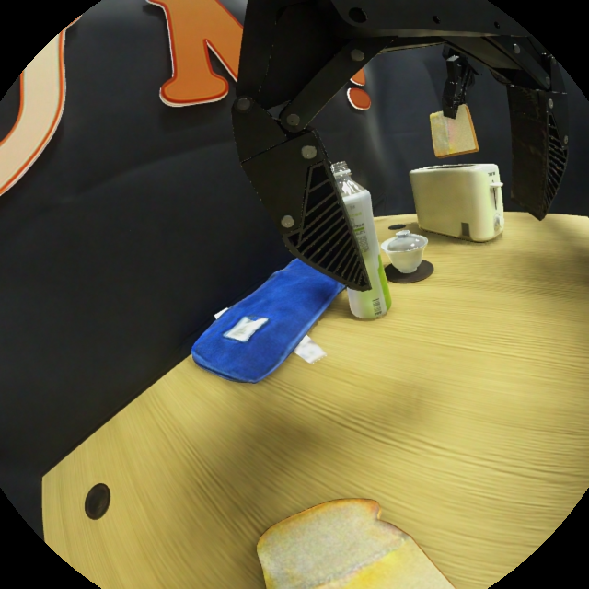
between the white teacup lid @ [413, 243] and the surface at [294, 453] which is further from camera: The white teacup lid @ [413, 243].
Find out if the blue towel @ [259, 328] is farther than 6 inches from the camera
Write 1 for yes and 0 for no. 1
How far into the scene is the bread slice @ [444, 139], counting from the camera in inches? 13.1 inches.
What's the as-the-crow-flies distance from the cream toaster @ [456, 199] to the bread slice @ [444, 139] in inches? 5.2 inches.
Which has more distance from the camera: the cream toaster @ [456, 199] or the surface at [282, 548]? The cream toaster @ [456, 199].
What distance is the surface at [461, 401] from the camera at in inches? 6.8 inches.
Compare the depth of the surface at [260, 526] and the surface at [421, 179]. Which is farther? The surface at [421, 179].
